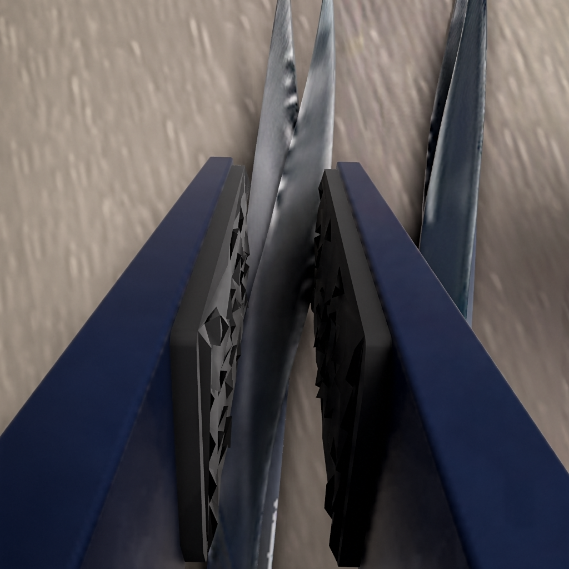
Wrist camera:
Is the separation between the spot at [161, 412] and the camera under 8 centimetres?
yes

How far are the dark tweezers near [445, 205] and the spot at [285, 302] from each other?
around 3.7 centimetres

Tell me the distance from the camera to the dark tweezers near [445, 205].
around 10.3 centimetres

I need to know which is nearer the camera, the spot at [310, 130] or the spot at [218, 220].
the spot at [218, 220]

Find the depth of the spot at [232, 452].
around 9.1 centimetres

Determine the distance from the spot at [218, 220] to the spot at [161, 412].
around 2.8 centimetres

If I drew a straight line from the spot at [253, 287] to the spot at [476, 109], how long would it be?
around 5.5 centimetres

